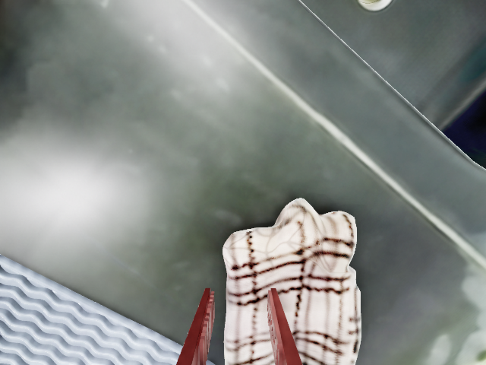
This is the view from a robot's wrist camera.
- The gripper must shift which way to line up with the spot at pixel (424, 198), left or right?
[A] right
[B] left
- [A]
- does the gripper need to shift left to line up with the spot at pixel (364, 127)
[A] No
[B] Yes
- [A]
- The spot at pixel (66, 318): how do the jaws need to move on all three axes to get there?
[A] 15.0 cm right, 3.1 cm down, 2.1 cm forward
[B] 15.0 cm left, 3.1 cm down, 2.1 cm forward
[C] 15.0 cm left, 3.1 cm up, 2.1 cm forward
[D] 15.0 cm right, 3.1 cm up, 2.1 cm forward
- [B]
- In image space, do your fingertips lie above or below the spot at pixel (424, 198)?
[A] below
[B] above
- [A]
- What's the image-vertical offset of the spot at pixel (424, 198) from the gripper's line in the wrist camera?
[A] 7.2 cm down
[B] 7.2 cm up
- [B]
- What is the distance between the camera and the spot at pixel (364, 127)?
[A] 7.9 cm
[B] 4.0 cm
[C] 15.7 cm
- [C]
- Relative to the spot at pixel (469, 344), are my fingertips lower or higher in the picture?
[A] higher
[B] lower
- [A]
